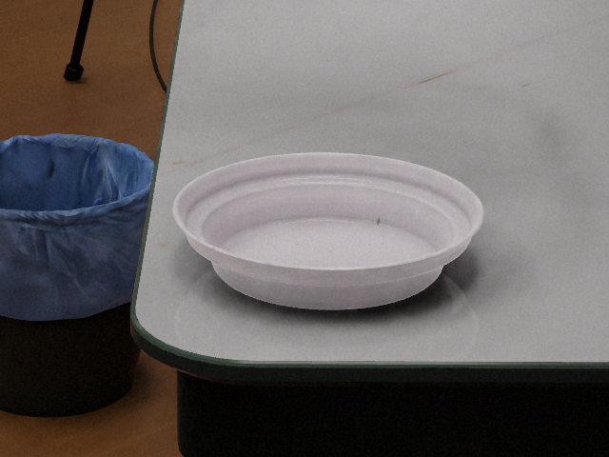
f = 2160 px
distance from the white round dish at [400, 212] to pixel [496, 302]: 5.9 cm
the white round dish at [400, 212] depth value: 66.7 cm
pixel [120, 178] / pixel [535, 244] distance: 160.9 cm
